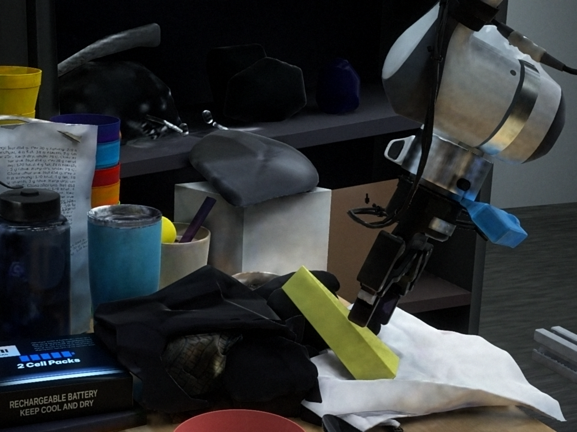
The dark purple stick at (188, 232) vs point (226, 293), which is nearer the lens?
point (226, 293)
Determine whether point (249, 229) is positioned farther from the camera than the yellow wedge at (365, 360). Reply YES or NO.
YES
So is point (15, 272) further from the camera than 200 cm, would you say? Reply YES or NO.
NO
